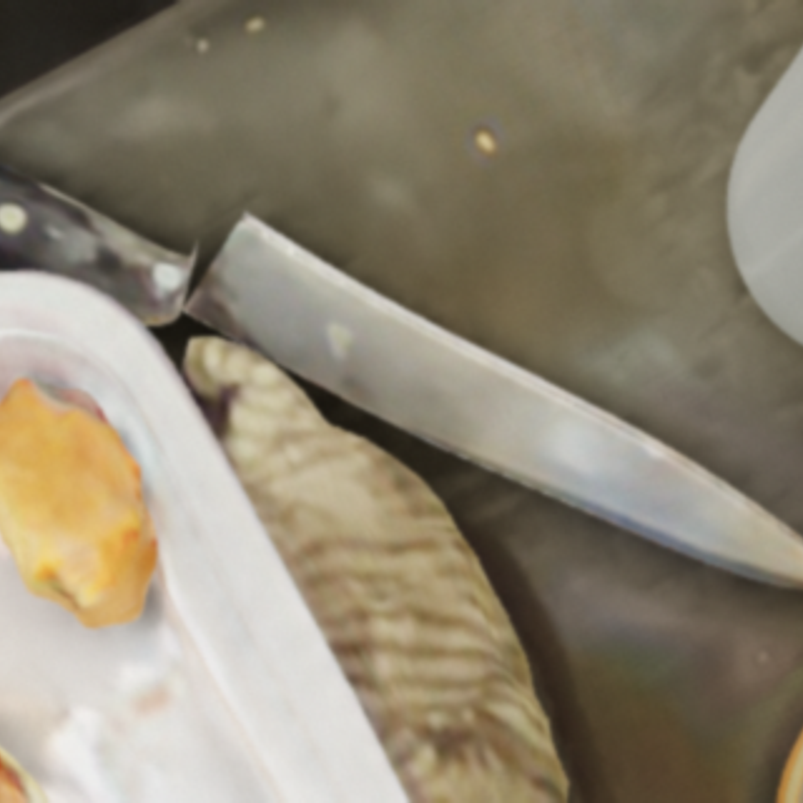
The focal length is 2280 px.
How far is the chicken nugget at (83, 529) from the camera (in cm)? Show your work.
Real size: about 6.2 cm
Edge pixels: (8, 386), (132, 621)
Apparent size = sqrt((132 - 8)^2 + (621 - 386)^2) = 266 px
Distance from the camera = focal length * real size / apparent size = 2280 * 6.2 / 266 = 53.1 cm
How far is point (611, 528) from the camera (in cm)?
54.8
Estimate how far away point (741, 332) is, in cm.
55.4
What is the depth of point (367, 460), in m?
0.522
